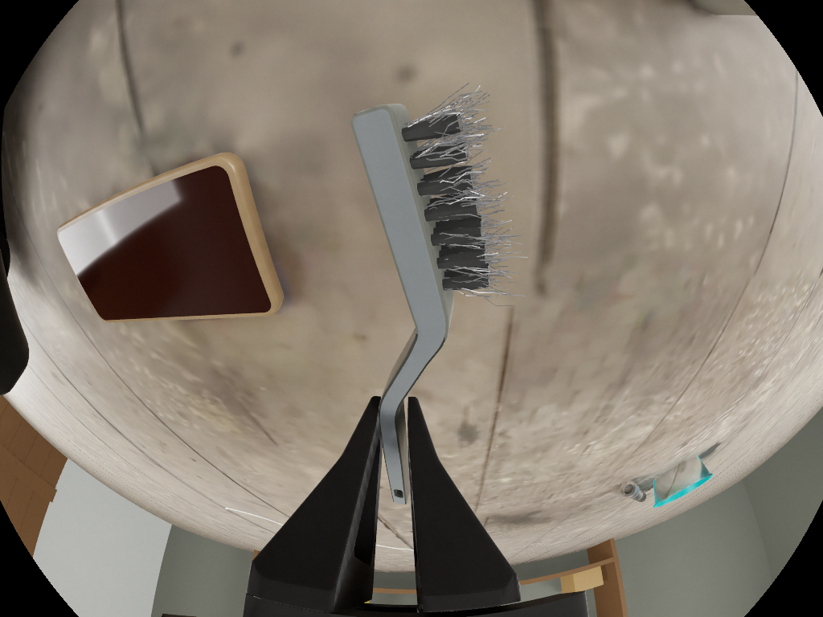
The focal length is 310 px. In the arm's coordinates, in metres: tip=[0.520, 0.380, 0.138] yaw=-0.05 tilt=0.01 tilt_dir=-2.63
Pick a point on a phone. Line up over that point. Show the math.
Phone: pixel (134, 241)
Spot straight below the gripper: (399, 326)
Offset right in the image ≈ -0.130 m
Offset up in the image ≈ 0.059 m
Image right, in the arm's axes = (cos(yaw), sin(yaw)) = (cos(-0.05), sin(-0.05)) = (0.999, -0.050)
Image up, in the arm's axes = (-sin(yaw), cos(yaw)) = (0.050, 0.999)
Move = offset right · image right + offset up · image up = -0.130 · (0.999, -0.050) + 0.059 · (0.050, 0.999) = (-0.127, 0.065) m
Target = tip + move = (0.520, 0.380) + (-0.127, 0.065) = (0.393, 0.445) m
Length of the move = √((-0.127)² + 0.065²) = 0.143 m
Lined up before the move (within 0.02 m)? 0.143 ≥ 0.02, so no
